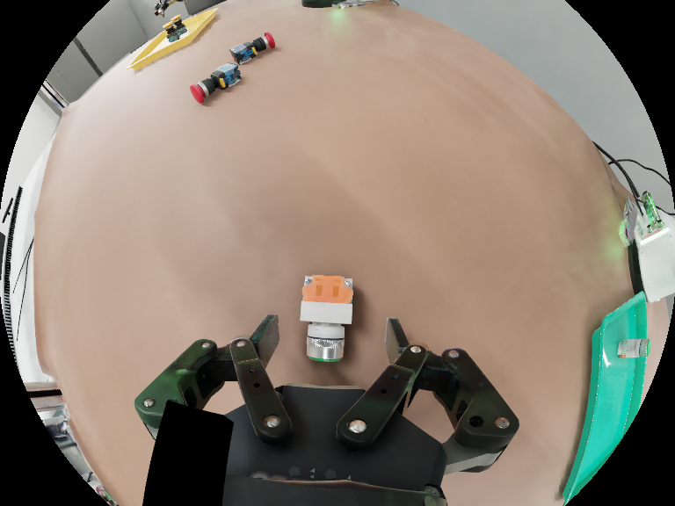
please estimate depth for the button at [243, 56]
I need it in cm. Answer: 28.9
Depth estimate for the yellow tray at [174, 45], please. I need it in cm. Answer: 35.4
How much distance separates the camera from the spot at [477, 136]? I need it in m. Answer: 0.243
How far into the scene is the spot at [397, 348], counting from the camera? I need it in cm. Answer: 11.3
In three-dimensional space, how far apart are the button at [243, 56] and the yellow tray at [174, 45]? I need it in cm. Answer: 38.1
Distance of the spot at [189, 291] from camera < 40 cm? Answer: yes
